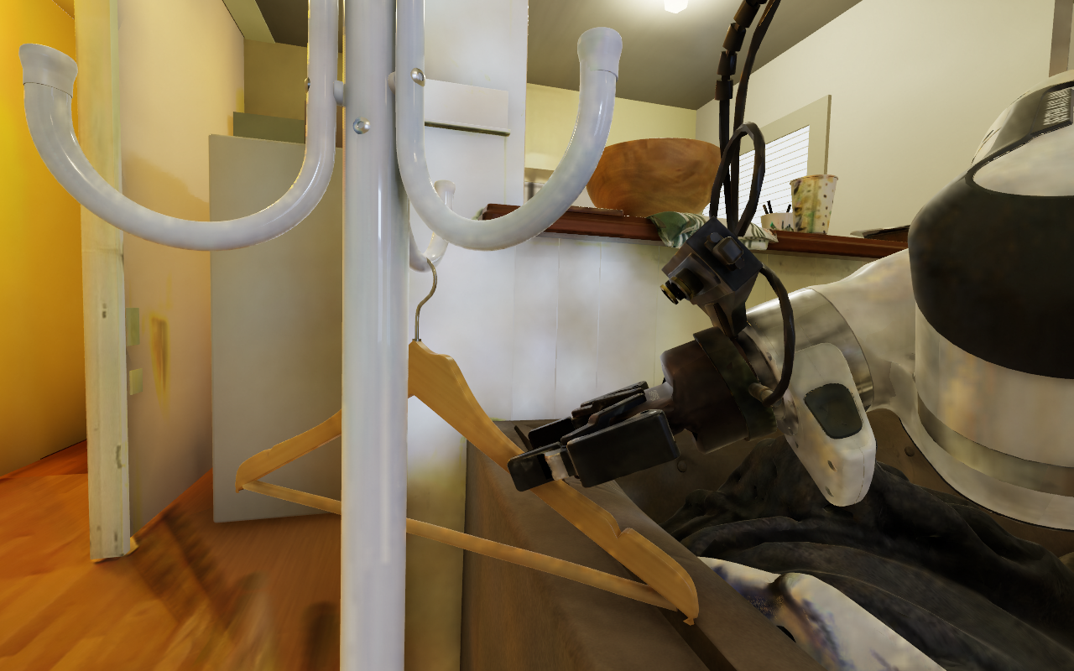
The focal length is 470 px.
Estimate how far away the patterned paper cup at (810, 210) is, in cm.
90.8
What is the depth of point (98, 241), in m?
1.56
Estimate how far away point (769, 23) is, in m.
0.25
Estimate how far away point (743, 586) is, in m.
0.37
